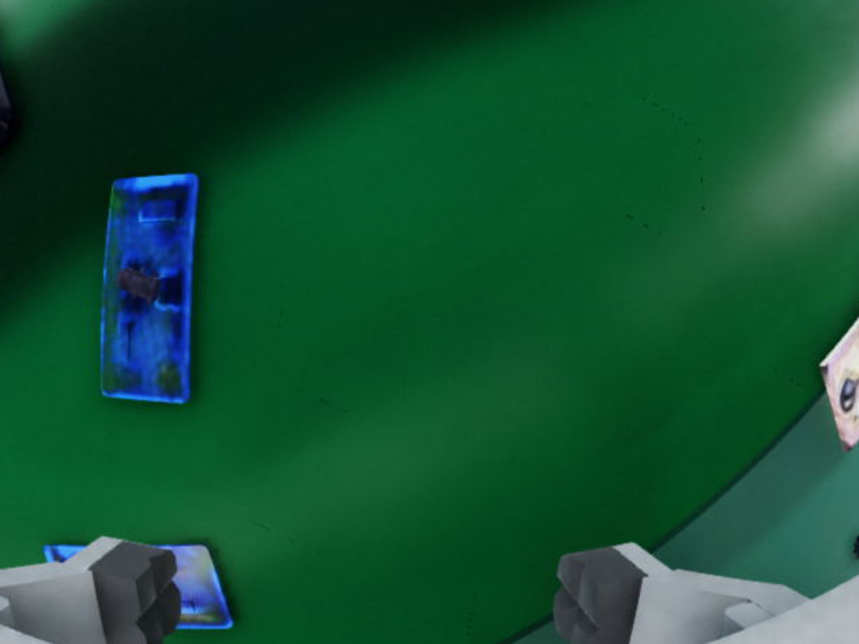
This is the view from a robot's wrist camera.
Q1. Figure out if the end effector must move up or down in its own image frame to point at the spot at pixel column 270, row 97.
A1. up

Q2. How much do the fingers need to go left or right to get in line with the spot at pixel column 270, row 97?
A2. left: 1.2 inches

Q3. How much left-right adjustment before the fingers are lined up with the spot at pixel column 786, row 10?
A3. right: 7.1 inches

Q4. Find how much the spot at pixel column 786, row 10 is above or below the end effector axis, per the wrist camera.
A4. up: 7.3 inches

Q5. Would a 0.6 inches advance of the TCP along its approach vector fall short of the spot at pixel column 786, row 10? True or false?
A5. true

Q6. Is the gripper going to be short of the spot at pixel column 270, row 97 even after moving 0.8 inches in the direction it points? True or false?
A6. true

